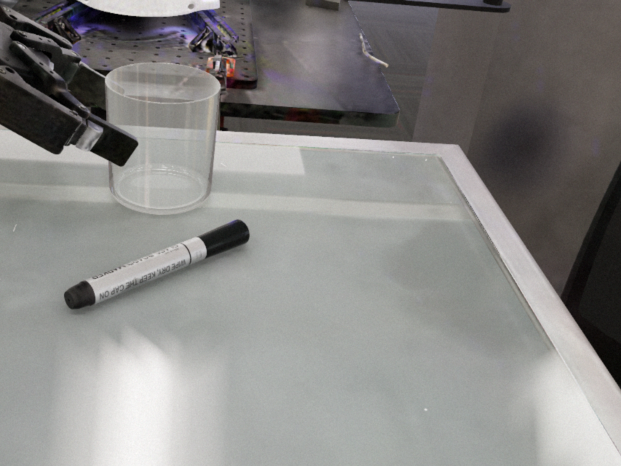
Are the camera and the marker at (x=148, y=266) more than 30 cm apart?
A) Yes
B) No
A)
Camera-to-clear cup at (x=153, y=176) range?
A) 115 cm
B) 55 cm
B)
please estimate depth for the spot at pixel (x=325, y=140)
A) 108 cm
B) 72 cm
B)
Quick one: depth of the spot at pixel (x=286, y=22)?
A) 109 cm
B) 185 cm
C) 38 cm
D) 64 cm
A)
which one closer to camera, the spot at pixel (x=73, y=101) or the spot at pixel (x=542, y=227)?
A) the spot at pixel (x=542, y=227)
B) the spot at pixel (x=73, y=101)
B)
